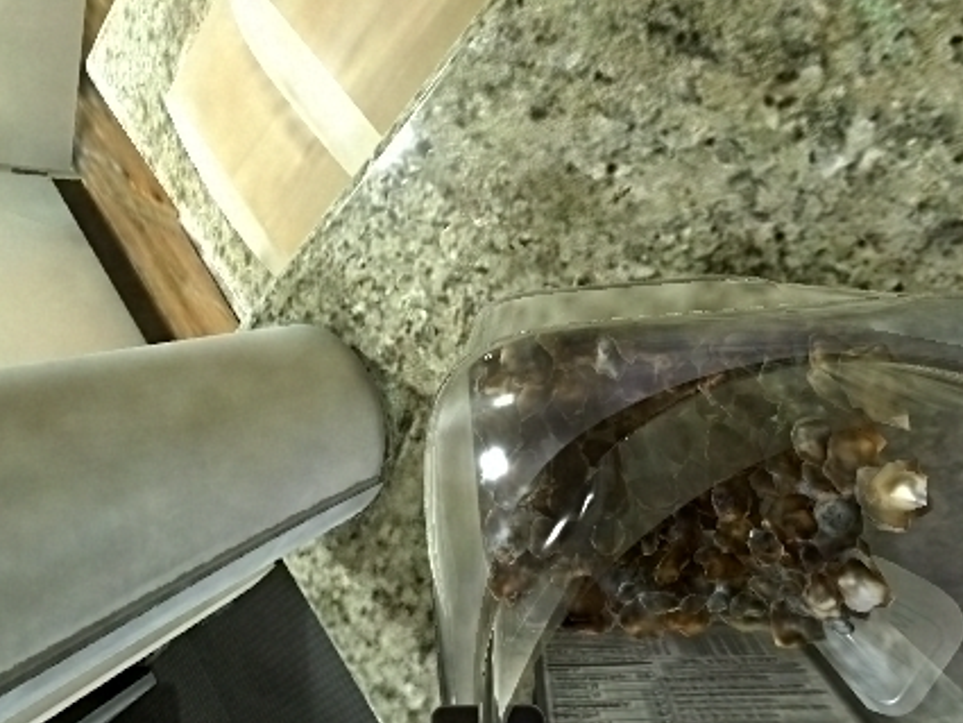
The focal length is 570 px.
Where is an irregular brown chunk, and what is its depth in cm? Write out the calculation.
Location: (893, 511)
Opposite edges: (856, 502), (928, 491)
Span in the image = sqrt((928 - 856)^2 + (502 - 491)^2) = 73 px
Actual span: about 1.8 cm
Distance = focal length * actual span / span in the image = 570 * 1.8 / 73 = 14.1 cm
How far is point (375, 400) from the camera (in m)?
0.36
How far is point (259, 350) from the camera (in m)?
0.32
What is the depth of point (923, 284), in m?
0.23
